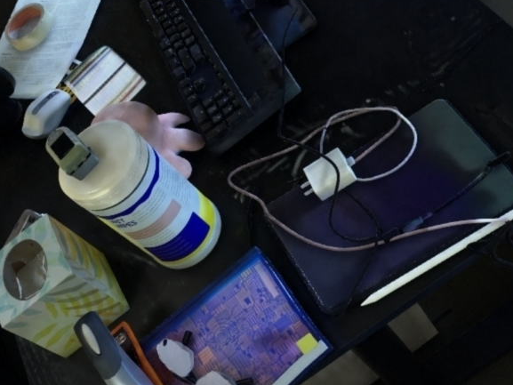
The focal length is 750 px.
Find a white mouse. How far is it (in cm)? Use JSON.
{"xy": [43, 116], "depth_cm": 123.4}
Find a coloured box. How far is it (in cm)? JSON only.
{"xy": [61, 295], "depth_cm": 93.7}
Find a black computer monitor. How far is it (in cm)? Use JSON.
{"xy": [225, 37], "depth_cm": 87.9}
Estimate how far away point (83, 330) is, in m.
0.865
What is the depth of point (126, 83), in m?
1.227
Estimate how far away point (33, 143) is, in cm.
126.7
